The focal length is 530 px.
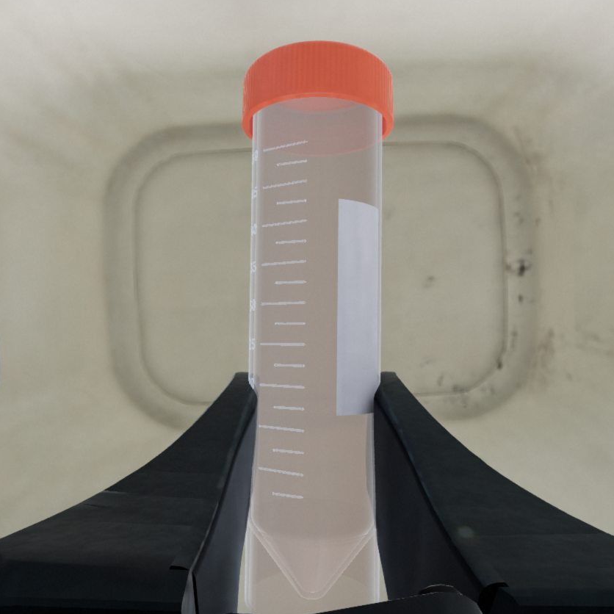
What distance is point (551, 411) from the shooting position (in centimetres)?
24.2

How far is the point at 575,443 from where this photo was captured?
21.6 centimetres

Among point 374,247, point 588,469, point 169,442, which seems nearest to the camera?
point 374,247

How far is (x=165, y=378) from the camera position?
27.6 centimetres

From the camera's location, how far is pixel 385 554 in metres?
0.100

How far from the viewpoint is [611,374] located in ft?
0.721

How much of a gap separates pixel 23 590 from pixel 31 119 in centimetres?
18.4

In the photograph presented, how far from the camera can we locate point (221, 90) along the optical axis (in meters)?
0.221

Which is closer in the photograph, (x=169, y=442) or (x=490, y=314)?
(x=169, y=442)

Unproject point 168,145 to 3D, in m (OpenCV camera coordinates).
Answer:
(-0.071, -0.083, 0.266)

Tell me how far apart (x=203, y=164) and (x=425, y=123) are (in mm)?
116

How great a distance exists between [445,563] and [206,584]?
0.029 m

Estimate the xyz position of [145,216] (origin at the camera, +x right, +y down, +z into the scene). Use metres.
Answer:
(-0.084, -0.047, 0.271)

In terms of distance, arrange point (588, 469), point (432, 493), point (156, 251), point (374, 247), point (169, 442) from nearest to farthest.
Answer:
point (432, 493) < point (374, 247) < point (588, 469) < point (169, 442) < point (156, 251)

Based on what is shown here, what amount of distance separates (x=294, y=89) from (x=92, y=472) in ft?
0.547

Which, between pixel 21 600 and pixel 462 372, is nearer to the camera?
pixel 21 600

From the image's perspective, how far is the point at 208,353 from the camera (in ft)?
0.906

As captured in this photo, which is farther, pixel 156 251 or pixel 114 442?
pixel 156 251

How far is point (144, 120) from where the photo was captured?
243 millimetres

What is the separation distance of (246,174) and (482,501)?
22.7 cm

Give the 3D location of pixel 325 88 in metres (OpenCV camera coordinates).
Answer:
(0.004, -0.044, 0.104)

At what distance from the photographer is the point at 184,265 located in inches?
10.74

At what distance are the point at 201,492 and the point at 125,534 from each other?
1.4cm
